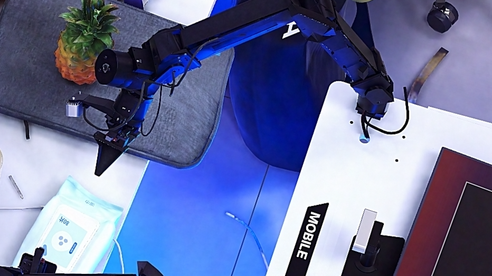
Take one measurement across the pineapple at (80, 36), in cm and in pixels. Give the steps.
True size: about 9.8 cm
Edges: (59, 34), (114, 41)
Size in pixels = sqrt((114 - 59)^2 + (41 - 34)^2) = 55 px
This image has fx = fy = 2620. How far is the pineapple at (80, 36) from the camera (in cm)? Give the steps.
Distance from the camera = focal length * true size / size in pixels = 2620 * 9.8 / 55 = 466.8 cm
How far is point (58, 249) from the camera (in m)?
4.470
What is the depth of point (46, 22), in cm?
471.3
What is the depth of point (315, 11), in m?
4.352
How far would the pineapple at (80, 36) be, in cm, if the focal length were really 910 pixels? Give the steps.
Distance from the camera = focal length * true size / size in pixels = 910 * 9.8 / 55 = 162.1 cm
